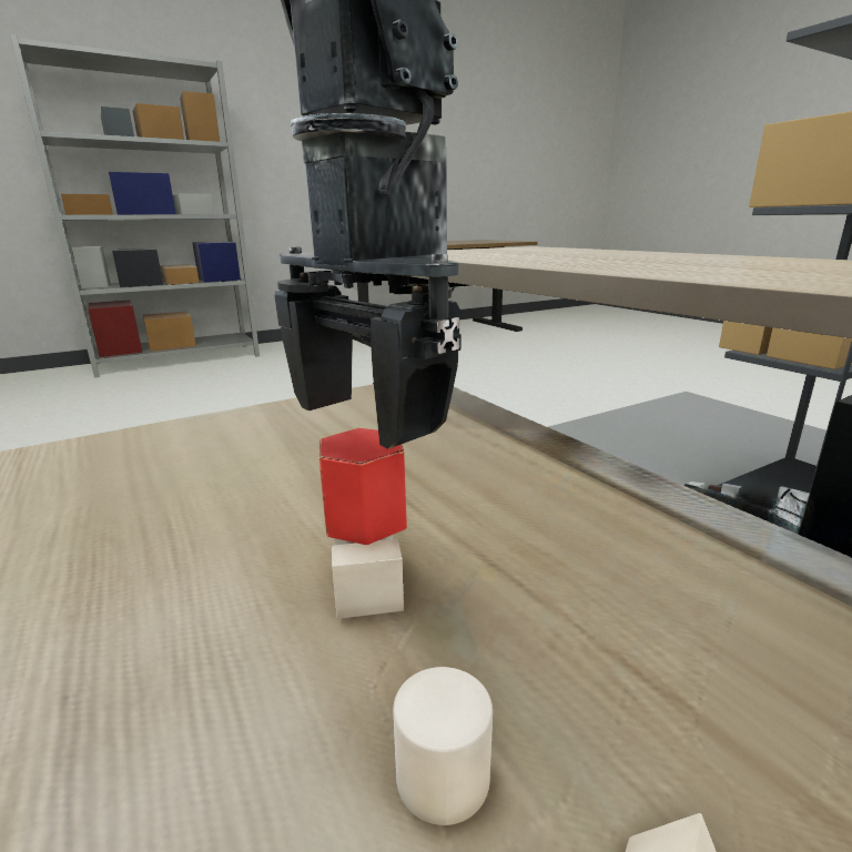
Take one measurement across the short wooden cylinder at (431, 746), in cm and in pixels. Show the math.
Actual span ≈ 2.8 cm
Endpoints: (394, 746), (491, 746)
Span in pixels = 491 - 394 = 97 px
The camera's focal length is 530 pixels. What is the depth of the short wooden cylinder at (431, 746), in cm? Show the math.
Depth = focal length · actual span / span in pixels = 530 · 2.8 / 97 = 15.3 cm
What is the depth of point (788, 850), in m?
0.145
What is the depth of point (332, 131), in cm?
16.7
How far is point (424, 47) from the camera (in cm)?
17.2
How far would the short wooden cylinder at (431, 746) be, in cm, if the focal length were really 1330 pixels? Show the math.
Depth = focal length · actual span / span in pixels = 1330 · 2.8 / 97 = 38.4 cm
